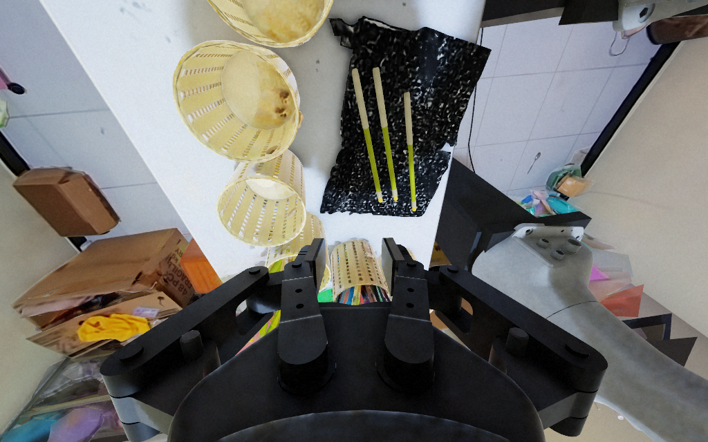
Question: Ranking the surface at (464, 221) and the light tan basket at (241, 83) by distance from the camera, which comes out farther?
Answer: The surface at (464, 221).

Question: What's the range from the camera to the yellow-green stick at (355, 71), in centimeters?
Answer: 24.2 cm.

Question: What's farther from the viewpoint: the surface at (574, 423) or the surface at (696, 389)?
Answer: The surface at (696, 389).

Question: Which sits closer to the camera, the surface at (550, 233) or the black speckled sheet at (438, 83), in this frame?
Answer: The black speckled sheet at (438, 83).

Question: What's the distance from my viewpoint to the surface at (396, 37), in centimeters?
Answer: 23.5 cm.

